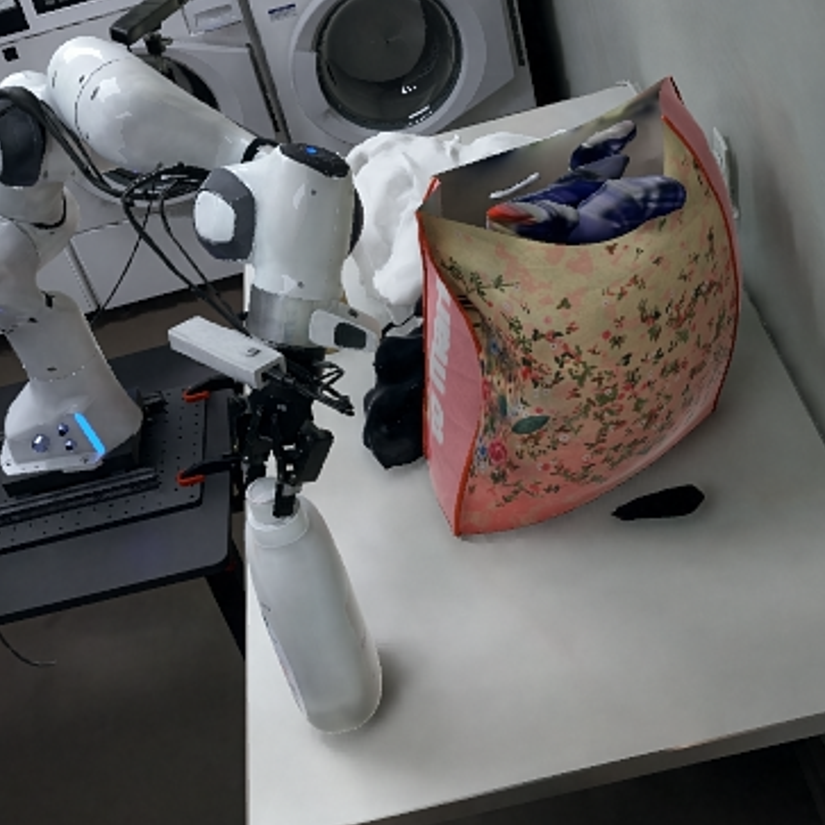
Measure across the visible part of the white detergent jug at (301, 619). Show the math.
Actual size ≈ 10.1 cm
Edges: (268, 632), (356, 599)
Size in pixels = √((356 − 268)² + (632 − 599)²) = 94 px
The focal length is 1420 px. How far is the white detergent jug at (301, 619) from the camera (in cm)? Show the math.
Depth = focal length × actual size / size in pixels = 1420 × 10.1 / 94 = 152.6 cm
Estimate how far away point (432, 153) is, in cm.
213.5
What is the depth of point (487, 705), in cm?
157.7
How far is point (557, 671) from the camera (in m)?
1.589
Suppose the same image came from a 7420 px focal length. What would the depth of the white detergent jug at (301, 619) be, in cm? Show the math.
Depth = focal length × actual size / size in pixels = 7420 × 10.1 / 94 = 797.3 cm
